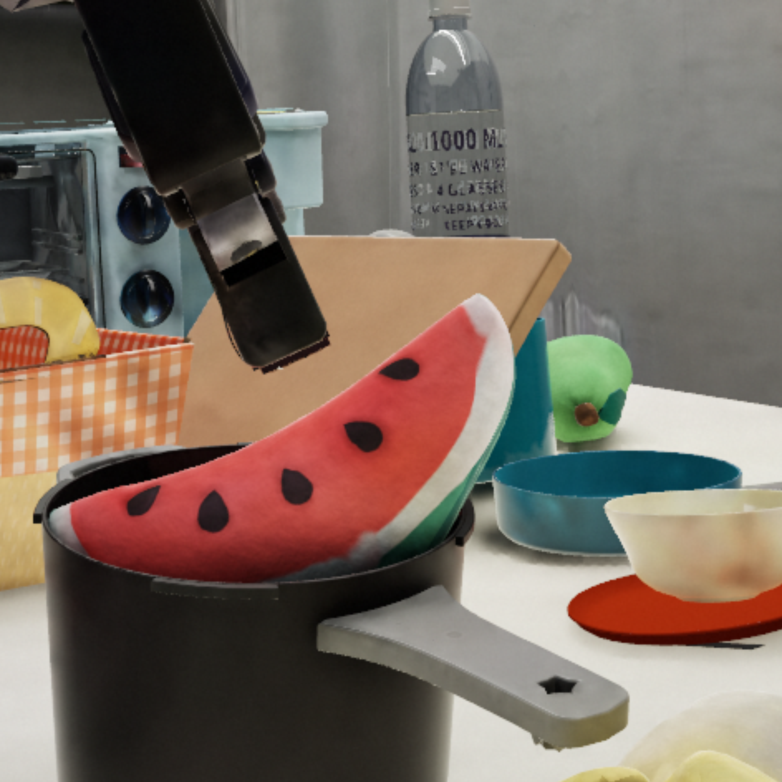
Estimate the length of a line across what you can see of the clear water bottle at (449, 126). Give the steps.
Physical size ≈ 7.0 cm
Edge pixels: (407, 129), (503, 124)
Size in the image = √((503 - 407)² + (129 - 124)²) = 96 px
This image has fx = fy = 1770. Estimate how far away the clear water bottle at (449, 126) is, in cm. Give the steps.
Depth = focal length · physical size / size in the image = 1770 · 7.0 / 96 = 129.1 cm
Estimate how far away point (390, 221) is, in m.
2.24
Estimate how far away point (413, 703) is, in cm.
44.3
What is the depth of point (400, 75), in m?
2.22
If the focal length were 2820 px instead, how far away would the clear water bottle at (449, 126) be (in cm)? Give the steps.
Depth = focal length · physical size / size in the image = 2820 · 7.0 / 96 = 205.6 cm
